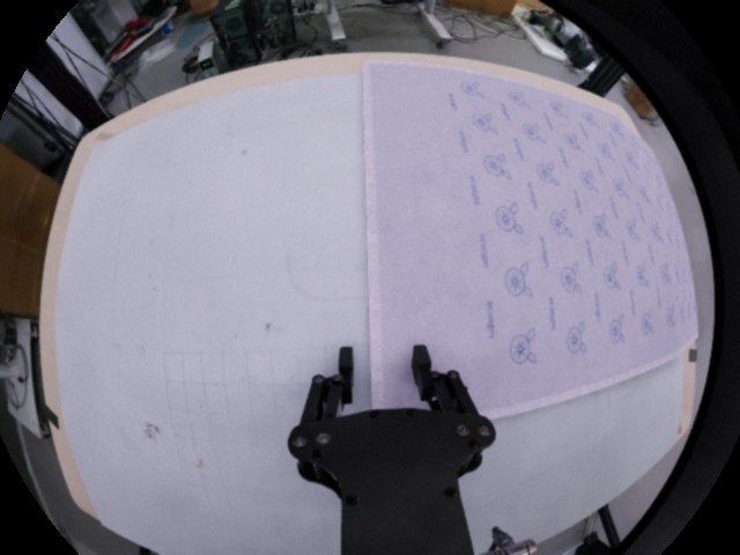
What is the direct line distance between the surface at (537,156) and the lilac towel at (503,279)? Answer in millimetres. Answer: 138 millimeters
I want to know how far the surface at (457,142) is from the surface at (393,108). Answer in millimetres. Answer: 67 millimeters
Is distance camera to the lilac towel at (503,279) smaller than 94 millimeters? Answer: Nope
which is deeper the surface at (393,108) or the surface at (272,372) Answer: The surface at (393,108)
